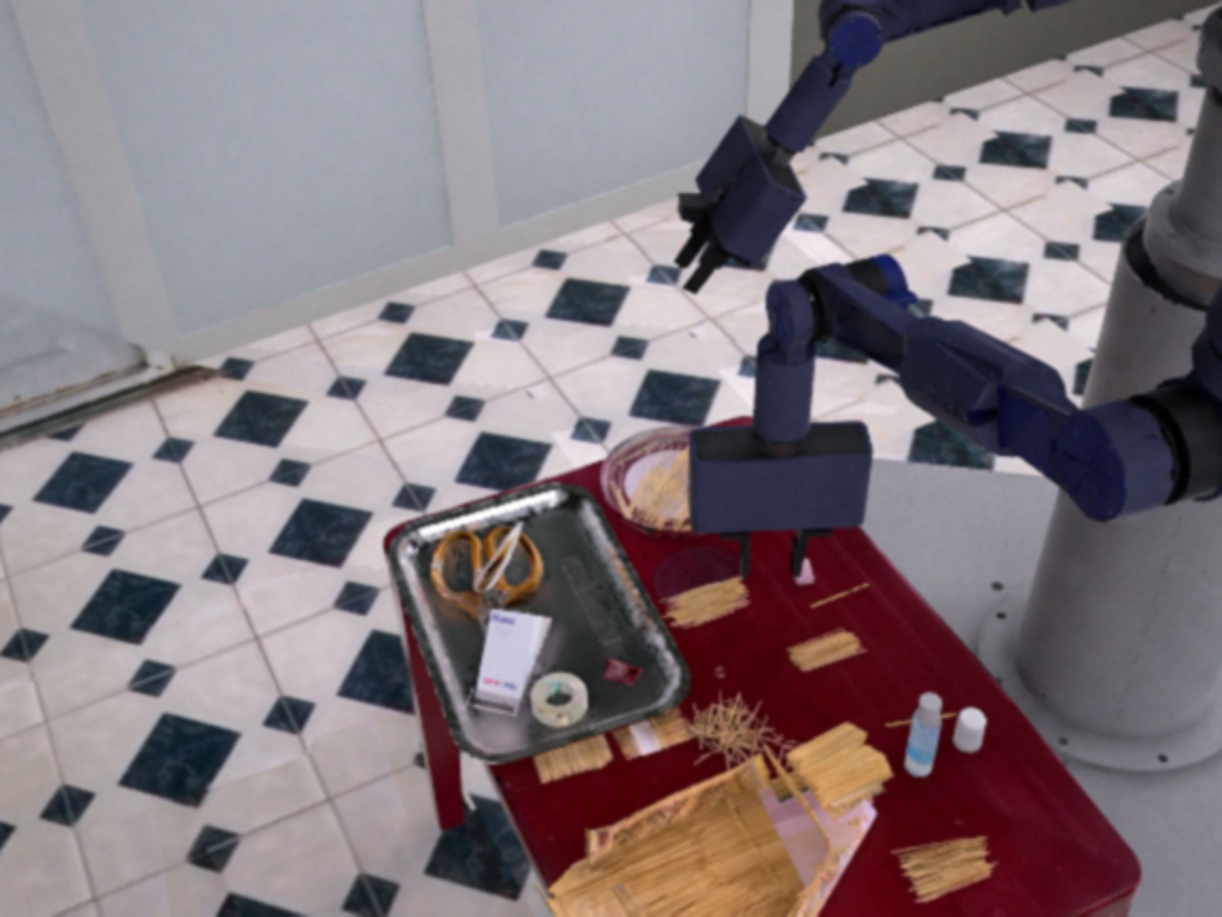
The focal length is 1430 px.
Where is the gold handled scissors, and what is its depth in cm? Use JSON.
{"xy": [503, 589], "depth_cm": 135.1}
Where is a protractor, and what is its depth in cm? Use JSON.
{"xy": [667, 578], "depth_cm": 135.4}
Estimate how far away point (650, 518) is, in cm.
141.4
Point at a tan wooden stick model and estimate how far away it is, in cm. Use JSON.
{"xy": [826, 814], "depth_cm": 114.9}
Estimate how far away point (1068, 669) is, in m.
1.343
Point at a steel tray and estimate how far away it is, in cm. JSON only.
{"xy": [643, 635], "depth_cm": 130.2}
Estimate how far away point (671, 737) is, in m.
1.220
